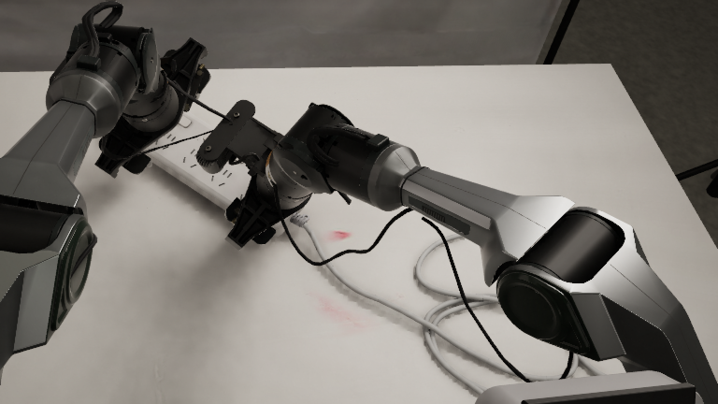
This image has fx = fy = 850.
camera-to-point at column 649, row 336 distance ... 580 millimeters
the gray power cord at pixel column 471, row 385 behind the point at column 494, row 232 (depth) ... 258 millimeters
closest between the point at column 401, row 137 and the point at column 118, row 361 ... the point at column 118, row 361
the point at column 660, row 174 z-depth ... 1148 millimeters
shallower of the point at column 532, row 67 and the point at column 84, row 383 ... the point at column 84, row 383
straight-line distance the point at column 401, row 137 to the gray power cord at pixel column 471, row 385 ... 362 millimeters
